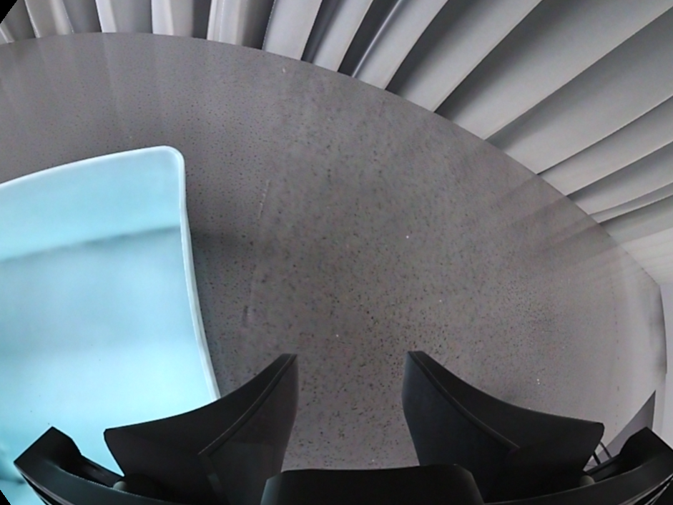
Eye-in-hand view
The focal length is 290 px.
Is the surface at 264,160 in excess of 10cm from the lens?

Yes

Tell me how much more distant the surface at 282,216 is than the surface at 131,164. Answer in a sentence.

Depth-wise, the surface at 282,216 exceeds the surface at 131,164 by 12.8cm.

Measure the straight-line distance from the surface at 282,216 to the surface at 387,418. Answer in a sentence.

The direct distance between the surface at 282,216 and the surface at 387,418 works out to 22.1cm.

